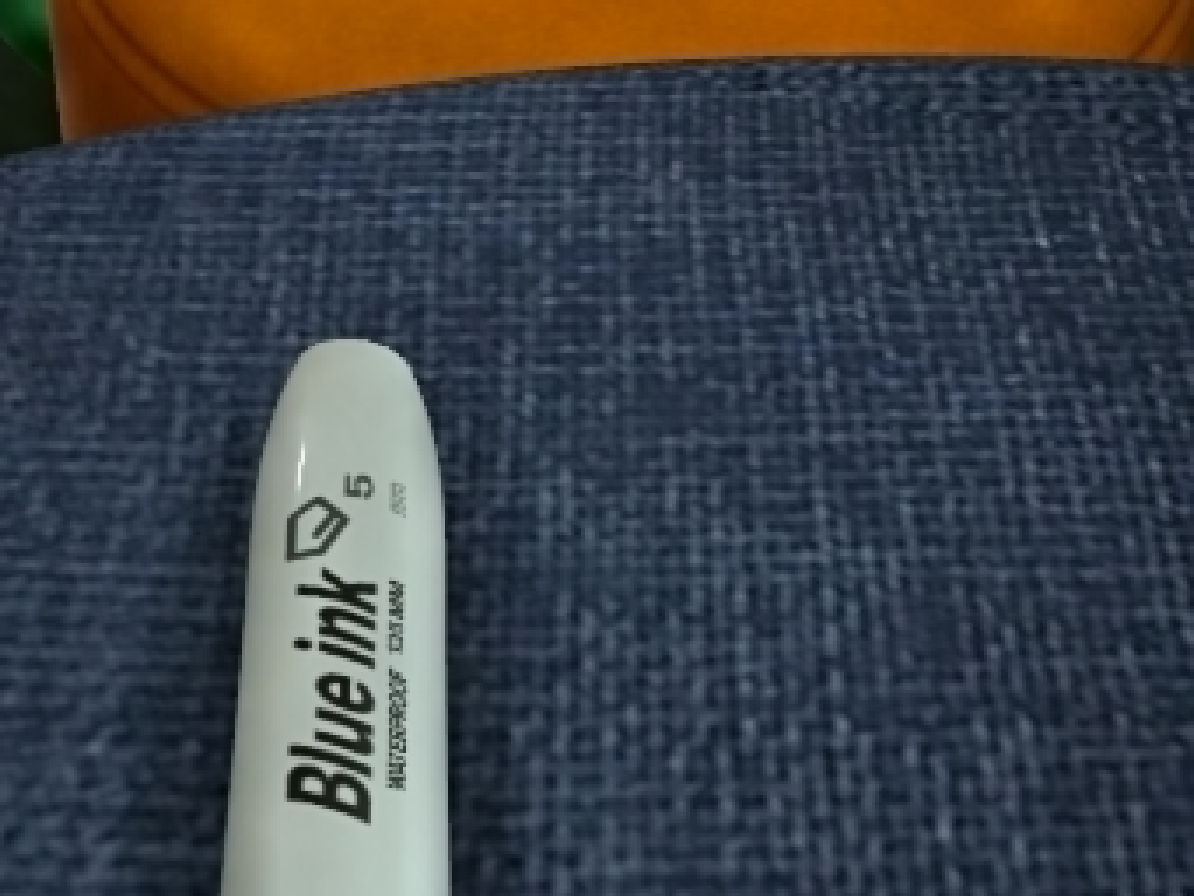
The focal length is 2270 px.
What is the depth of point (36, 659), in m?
0.24
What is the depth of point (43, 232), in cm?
28.7
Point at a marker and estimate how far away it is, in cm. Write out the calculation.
Pixel: (334, 813)
Edges: (238, 672), (443, 672)
Apparent span = 443 - 238 = 205 px
Physical span ≈ 2.0 cm
Distance from the camera = focal length × physical span / apparent span = 2270 × 2.0 / 205 = 22.1 cm
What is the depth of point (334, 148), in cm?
29.8
